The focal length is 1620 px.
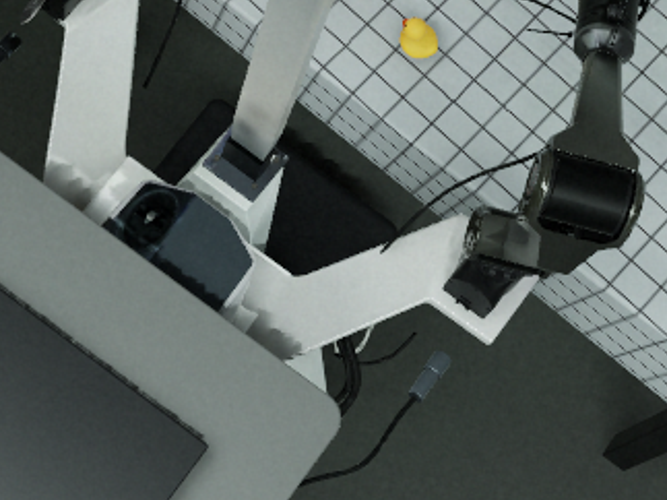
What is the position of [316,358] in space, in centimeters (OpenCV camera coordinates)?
(-2.2, 14.2, 211.5)

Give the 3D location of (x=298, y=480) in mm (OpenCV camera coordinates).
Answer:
(-37, 244, 1709)

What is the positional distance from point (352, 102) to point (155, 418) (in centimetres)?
49.5

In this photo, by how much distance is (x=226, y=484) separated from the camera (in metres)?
1.697

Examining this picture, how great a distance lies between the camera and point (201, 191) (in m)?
1.882

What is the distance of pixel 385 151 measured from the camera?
79.46 inches

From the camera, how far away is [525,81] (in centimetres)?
198.6

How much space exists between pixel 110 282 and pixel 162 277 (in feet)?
0.184

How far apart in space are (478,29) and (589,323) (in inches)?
15.38

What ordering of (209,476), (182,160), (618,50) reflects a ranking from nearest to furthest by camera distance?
(618,50) < (209,476) < (182,160)

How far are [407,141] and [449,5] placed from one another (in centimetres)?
18.5

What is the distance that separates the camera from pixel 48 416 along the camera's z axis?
1669mm

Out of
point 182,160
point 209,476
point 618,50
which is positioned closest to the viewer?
point 618,50

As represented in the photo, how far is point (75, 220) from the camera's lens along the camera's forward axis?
175.0cm

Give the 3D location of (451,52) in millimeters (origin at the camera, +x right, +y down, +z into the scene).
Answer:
(143, -240, 1982)

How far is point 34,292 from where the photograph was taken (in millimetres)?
1722

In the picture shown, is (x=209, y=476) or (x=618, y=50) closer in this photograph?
(x=618, y=50)

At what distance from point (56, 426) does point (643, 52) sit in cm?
86.7

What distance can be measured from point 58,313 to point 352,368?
2.567 ft

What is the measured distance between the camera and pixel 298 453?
1717mm

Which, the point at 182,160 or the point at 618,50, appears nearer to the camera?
the point at 618,50

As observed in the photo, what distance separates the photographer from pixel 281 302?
74.67 inches
